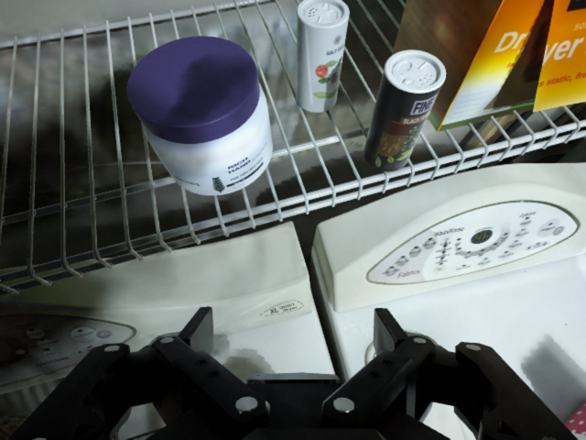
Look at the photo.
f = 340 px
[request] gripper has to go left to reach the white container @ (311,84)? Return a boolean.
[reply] false
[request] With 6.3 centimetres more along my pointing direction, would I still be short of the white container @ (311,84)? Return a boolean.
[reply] true
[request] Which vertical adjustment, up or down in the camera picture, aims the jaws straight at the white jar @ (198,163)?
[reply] I'd say up.
